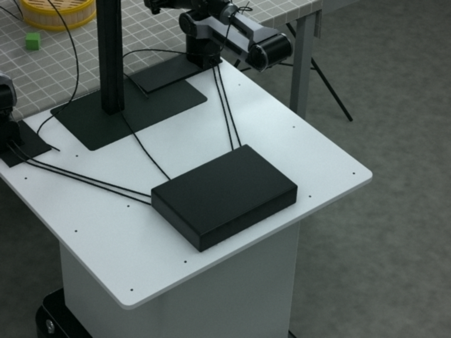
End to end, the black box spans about 0.29 meters.
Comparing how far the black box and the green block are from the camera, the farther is the green block.
